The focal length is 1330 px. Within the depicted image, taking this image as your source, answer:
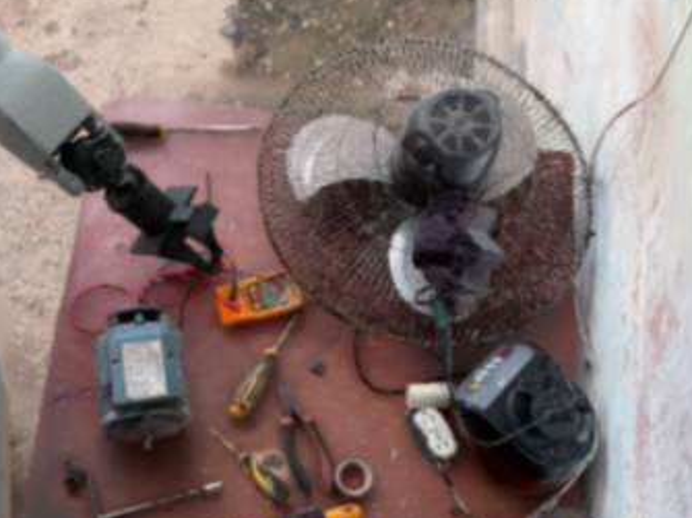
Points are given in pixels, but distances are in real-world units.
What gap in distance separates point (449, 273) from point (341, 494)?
0.303m

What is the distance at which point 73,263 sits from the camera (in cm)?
173.2

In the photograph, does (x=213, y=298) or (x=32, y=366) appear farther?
(x=32, y=366)

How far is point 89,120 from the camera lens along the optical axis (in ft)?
5.232

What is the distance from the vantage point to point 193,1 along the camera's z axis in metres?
2.765

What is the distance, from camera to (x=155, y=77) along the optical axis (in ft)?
8.776

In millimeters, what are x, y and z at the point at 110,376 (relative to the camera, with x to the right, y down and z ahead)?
(-276, 138, 1548)

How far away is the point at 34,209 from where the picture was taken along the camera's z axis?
2.519 m

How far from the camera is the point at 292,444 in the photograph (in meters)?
1.654

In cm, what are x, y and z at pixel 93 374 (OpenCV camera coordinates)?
(-31.9, 14.7, 167.3)

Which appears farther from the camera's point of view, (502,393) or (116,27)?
(116,27)

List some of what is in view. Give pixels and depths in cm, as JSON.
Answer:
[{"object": "wire cage fan", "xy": [455, 170], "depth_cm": 161.3}, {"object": "orange multimeter", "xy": [240, 300], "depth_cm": 171.0}]

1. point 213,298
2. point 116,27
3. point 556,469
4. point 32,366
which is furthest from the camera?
point 116,27

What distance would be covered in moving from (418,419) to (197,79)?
4.002 ft

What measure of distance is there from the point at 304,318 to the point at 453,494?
29.4 cm

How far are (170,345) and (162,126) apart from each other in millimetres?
387

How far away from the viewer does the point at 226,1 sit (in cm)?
277.7

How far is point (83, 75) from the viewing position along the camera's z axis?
2.657m
